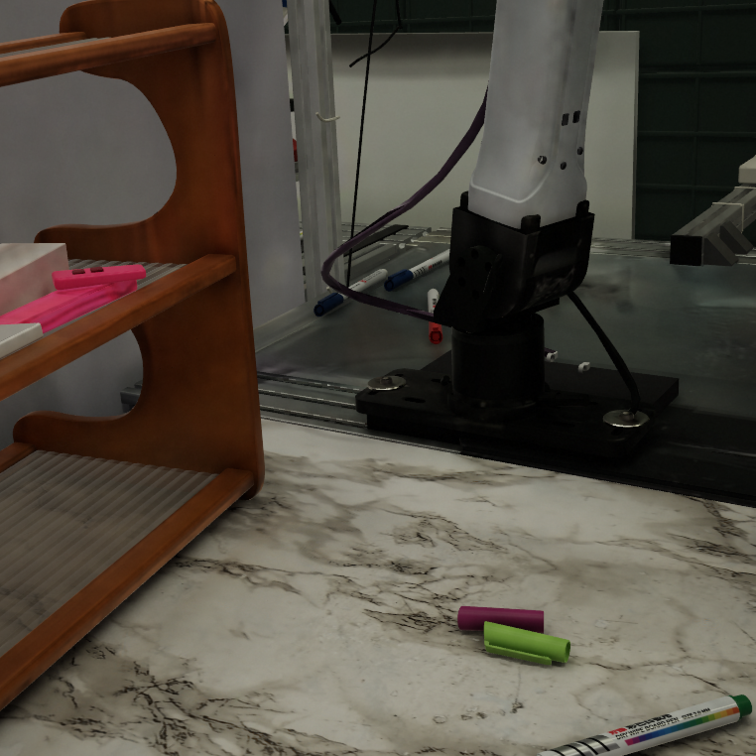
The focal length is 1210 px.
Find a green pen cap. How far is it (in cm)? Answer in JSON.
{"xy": [495, 638], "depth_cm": 58.7}
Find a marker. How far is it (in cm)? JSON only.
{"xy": [433, 262], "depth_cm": 126.4}
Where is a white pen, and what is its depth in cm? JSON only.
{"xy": [673, 726], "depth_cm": 51.1}
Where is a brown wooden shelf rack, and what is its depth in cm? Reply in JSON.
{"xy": [63, 568], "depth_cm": 67.3}
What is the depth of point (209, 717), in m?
0.560
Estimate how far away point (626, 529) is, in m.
0.700
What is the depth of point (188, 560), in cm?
70.9
